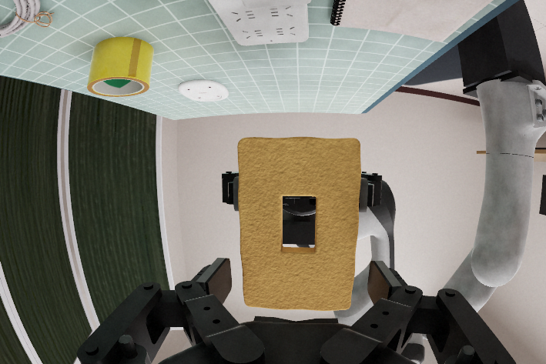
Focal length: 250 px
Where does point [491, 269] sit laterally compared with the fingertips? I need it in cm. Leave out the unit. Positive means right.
32.2
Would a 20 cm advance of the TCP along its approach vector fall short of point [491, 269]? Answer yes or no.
no
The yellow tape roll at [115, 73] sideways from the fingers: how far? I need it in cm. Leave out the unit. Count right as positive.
-23.5
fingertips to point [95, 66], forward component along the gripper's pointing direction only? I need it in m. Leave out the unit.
0.088
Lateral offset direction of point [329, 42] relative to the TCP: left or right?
right
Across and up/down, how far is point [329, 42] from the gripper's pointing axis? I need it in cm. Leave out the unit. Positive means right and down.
[3.9, -25.1]
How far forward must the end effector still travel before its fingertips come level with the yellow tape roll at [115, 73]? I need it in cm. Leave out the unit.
9.8
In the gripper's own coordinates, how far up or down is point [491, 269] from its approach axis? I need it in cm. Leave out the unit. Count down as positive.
9.3
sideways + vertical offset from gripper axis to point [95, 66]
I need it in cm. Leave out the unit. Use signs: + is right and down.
[-26.9, -21.1]
